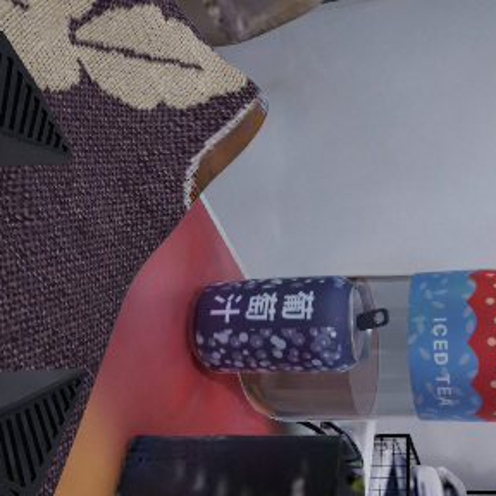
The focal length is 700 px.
So how long's the purple drink can?
Answer: 13.2 centimetres.
I want to know how far the purple drink can is from the camera.
Answer: 43.6 centimetres.
Would the purple drink can make it through a 3 centimetres-wide passage? Reply YES or NO.
Answer: NO.
